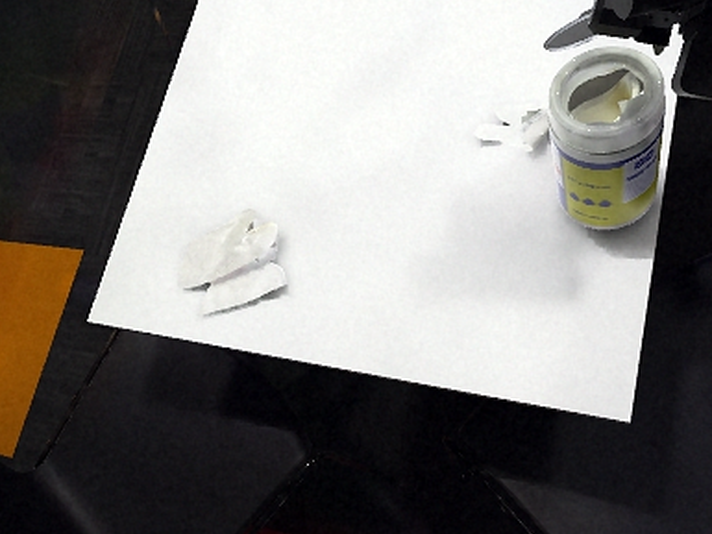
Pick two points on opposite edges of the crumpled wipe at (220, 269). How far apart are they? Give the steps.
Physical span ≈ 15.7 cm
Endpoints: (183, 288), (277, 241)
Apparent span = √((277 − 183)² + (288 − 241)²) = 105 px
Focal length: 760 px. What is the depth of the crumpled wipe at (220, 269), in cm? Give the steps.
Depth = focal length × physical span / apparent span = 760 × 15.7 / 105 = 113.6 cm
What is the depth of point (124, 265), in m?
1.17
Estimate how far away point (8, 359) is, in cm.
214.9
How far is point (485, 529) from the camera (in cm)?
151.4
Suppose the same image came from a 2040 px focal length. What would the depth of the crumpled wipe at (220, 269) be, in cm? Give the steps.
Depth = focal length × physical span / apparent span = 2040 × 15.7 / 105 = 305.0 cm
